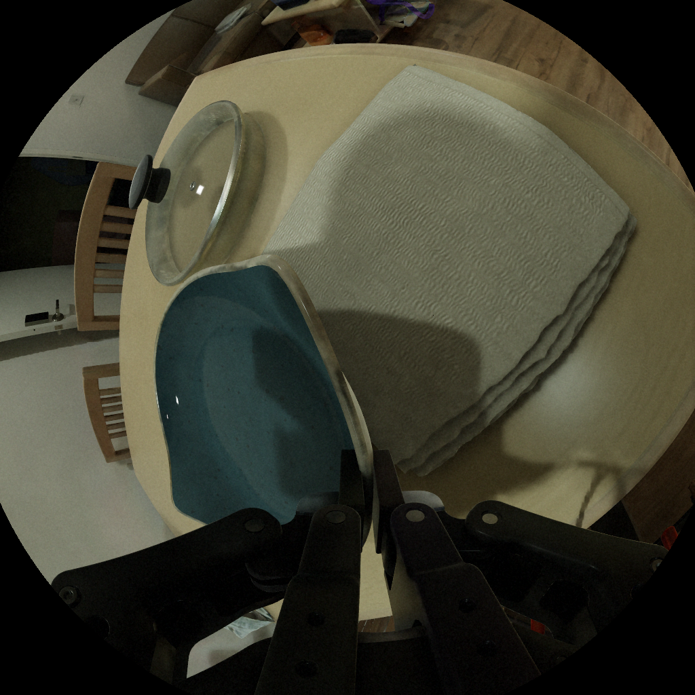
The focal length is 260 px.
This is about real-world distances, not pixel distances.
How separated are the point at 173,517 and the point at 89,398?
507mm

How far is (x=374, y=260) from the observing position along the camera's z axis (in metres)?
0.139

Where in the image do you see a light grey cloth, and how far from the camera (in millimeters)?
(414, 291), 129 millimeters

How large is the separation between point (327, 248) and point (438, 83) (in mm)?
136

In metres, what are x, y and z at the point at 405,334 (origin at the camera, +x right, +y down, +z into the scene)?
(0.030, -0.007, 0.132)

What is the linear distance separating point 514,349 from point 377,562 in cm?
23.0

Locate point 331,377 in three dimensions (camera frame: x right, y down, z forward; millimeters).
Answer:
(-5, 9, 76)

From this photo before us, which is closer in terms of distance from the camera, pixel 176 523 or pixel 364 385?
pixel 364 385

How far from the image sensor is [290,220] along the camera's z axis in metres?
0.162

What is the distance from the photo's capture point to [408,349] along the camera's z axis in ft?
0.431

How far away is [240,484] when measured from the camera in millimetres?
159

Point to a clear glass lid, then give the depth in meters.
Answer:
(189, 182), 0.161 meters

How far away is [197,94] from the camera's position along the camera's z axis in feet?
0.741

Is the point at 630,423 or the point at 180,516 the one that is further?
the point at 180,516

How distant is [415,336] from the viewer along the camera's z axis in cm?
12.9

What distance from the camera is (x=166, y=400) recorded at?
17.2cm

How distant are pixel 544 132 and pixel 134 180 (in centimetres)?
32.0

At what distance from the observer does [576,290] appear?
0.090 metres

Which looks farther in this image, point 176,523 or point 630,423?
point 176,523
